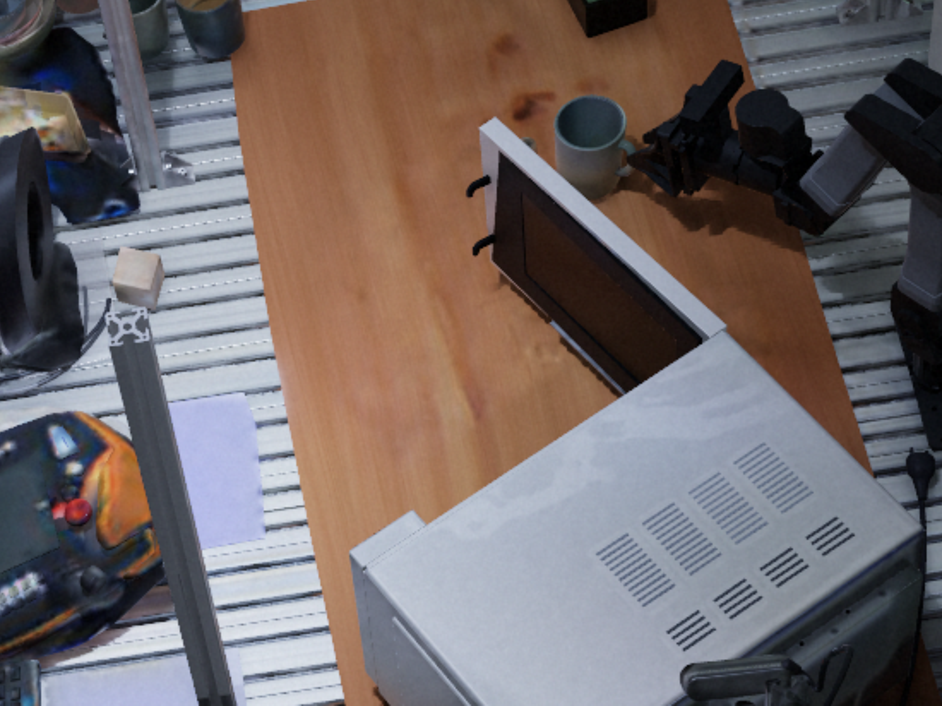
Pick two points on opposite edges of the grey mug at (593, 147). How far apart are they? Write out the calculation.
Actual span ≈ 11.7 cm
Opposite edges: (586, 95), (601, 196)
Span in pixels = √((601 - 586)² + (196 - 95)²) = 102 px
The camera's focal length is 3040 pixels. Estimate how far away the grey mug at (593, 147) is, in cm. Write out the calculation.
Distance from the camera = focal length × actual span / span in pixels = 3040 × 11.7 / 102 = 348.7 cm
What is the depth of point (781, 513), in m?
2.898
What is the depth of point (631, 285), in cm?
309.7
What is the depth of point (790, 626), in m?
2.837
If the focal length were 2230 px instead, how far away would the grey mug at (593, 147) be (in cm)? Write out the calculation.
Distance from the camera = focal length × actual span / span in pixels = 2230 × 11.7 / 102 = 255.8 cm
